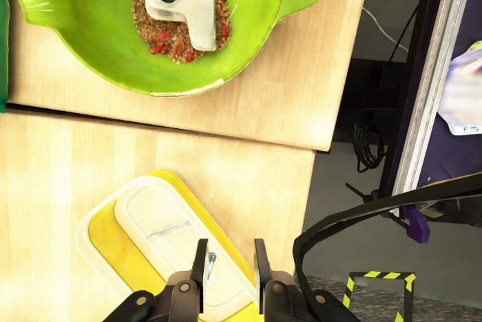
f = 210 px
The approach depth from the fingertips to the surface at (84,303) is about 12.5 centimeters.
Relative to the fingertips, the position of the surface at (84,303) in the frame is lower.
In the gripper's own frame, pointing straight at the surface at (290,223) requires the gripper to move down.
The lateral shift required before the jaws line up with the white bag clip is 4.0 centimeters to the left.
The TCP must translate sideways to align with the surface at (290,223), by 8.1 centimeters to the right.
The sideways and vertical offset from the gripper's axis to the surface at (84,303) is 20.7 centimeters to the left and 17.2 centimeters down.
